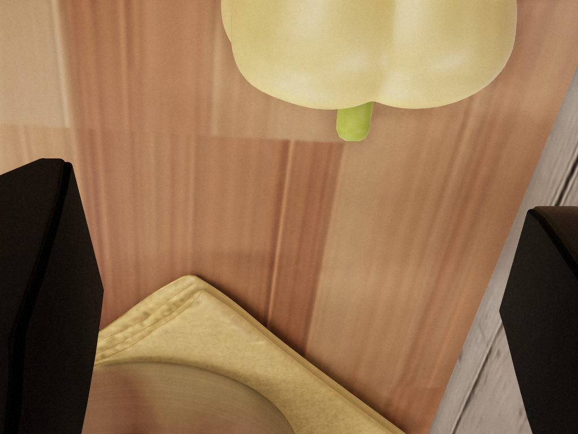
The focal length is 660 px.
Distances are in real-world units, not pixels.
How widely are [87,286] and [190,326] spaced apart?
0.098 meters

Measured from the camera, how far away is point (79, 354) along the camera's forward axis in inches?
2.92

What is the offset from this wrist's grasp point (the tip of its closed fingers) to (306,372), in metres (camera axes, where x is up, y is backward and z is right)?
(-0.041, -0.108, 0.003)

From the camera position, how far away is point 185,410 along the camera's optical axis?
0.169 m

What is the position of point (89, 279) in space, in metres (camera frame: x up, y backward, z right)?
(-0.008, -0.081, -0.024)

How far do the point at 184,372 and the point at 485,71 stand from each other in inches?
4.70

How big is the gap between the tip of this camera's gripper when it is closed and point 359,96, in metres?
0.026

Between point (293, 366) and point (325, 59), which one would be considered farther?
point (293, 366)

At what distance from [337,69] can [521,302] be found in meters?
0.039

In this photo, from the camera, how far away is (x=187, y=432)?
164 mm

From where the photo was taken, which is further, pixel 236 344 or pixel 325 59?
pixel 236 344

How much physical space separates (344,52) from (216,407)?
0.373 ft

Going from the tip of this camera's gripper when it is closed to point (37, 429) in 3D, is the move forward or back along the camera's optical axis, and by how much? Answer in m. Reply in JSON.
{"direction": "back", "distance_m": 0.027}

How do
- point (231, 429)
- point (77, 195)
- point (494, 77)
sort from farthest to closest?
point (231, 429)
point (494, 77)
point (77, 195)

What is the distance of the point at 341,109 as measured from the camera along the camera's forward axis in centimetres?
11.8

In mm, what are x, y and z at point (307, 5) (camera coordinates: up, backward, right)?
(28, -89, 2)

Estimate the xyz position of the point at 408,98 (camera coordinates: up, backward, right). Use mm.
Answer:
(18, -98, 18)

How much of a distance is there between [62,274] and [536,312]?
5.2 cm

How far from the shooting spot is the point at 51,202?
71mm

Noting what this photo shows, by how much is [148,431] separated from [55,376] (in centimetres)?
10.3

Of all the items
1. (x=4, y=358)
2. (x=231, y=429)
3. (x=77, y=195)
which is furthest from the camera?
(x=231, y=429)

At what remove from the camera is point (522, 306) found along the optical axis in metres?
0.079

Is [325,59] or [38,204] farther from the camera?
[325,59]

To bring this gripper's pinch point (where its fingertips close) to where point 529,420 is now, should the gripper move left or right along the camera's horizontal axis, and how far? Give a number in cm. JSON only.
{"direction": "right", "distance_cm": 2.5}

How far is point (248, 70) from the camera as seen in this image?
9.8cm

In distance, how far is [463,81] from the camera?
9.6cm

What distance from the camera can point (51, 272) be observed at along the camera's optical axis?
6.6 cm
